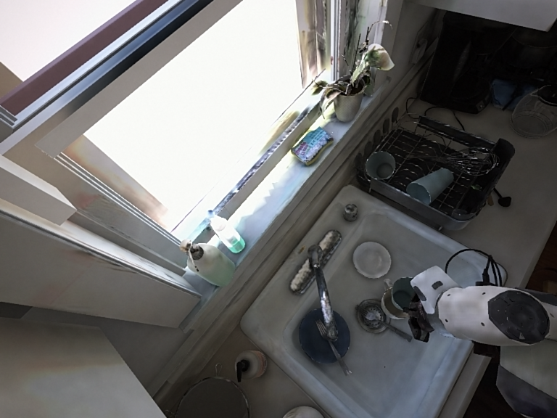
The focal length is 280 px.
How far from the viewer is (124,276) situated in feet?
1.394

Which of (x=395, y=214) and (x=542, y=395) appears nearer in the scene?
(x=542, y=395)

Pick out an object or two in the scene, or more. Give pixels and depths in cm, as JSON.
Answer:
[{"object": "coffee maker", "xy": [444, 84], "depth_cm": 105.6}, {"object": "chrome faucet", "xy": [330, 316], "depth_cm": 70.0}, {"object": "orchid", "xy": [344, 112], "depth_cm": 79.4}, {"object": "soap bottle", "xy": [217, 223], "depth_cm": 59.6}, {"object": "white dish", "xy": [371, 259], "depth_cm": 107.3}]

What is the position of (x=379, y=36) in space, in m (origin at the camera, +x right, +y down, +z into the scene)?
(0.259, -0.441, 0.712)

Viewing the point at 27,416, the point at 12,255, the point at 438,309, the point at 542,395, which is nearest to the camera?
the point at 27,416

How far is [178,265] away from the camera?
0.691m

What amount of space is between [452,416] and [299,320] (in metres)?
0.471

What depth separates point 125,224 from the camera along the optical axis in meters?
0.490

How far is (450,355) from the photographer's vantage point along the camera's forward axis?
74.2 centimetres

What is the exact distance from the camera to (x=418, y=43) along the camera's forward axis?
3.269ft

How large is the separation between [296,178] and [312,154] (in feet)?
0.269

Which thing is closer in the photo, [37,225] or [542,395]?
[37,225]

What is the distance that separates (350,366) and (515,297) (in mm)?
684

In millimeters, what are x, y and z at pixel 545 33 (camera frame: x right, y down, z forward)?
(1057, -696, 1102)

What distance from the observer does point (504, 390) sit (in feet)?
1.377

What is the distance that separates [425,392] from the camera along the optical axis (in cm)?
72.5

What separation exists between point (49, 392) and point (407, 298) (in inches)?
32.89

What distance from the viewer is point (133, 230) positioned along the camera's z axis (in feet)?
1.676
